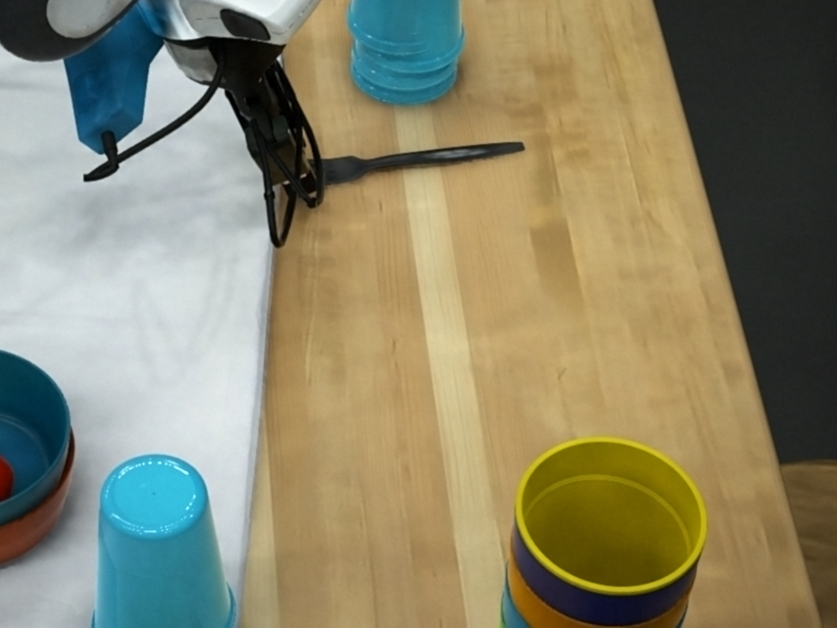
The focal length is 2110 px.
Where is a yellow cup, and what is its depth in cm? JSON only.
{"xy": [598, 507], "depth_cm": 102.5}
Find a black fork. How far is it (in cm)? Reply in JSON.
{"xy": [338, 169], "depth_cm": 144.7}
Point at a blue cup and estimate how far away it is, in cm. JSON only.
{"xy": [437, 4], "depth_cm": 143.7}
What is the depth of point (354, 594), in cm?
120.8
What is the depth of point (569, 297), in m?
1.37
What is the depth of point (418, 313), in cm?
135.8
